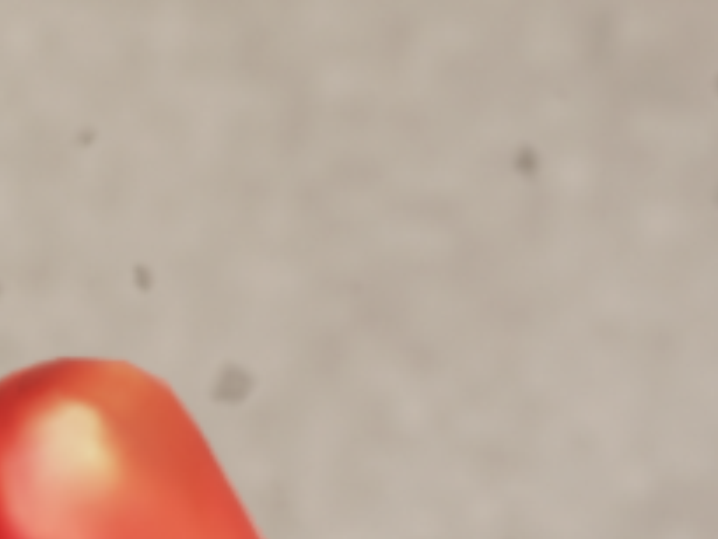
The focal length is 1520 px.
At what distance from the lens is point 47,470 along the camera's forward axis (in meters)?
0.076

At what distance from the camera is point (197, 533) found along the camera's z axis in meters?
0.080

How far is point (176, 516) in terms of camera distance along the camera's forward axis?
3.11 inches

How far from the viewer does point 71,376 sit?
8.1 cm

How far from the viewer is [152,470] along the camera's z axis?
78 millimetres
